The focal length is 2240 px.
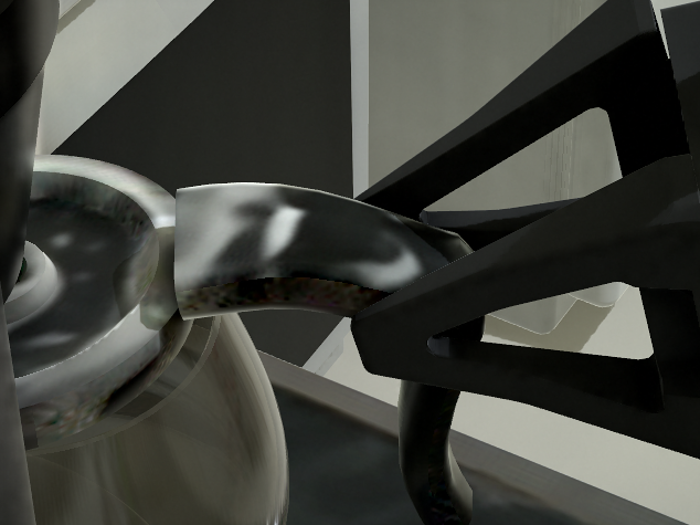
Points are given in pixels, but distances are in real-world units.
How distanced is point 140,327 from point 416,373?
2.26 inches

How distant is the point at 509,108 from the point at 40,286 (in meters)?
0.106

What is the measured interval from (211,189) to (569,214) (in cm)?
8.4

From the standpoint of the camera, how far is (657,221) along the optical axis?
417 millimetres

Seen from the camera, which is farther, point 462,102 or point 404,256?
point 462,102

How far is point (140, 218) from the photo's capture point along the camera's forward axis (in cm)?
49.0

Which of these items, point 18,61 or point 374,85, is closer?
point 18,61

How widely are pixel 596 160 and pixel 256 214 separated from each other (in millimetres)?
1456

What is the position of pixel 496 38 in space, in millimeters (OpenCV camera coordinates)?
(123, -188, 1885)

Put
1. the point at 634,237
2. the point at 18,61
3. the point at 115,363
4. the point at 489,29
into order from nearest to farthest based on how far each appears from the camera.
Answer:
the point at 18,61
the point at 634,237
the point at 115,363
the point at 489,29

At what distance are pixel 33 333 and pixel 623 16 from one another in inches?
5.49

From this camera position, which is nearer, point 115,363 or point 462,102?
point 115,363

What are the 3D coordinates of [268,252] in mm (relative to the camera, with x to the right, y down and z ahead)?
(-17, -2, 460)

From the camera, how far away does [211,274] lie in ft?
1.503

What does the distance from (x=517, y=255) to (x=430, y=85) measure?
5.019 feet

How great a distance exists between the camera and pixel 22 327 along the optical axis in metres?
0.468

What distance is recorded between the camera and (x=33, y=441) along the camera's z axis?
1.476 feet

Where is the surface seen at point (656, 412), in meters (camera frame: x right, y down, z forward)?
(0.062, 0.030, 0.451)

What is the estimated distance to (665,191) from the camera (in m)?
0.421

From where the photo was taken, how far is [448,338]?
0.462m

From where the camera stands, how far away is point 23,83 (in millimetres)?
396

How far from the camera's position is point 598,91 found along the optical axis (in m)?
0.468

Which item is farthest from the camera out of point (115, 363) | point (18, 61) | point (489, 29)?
point (489, 29)
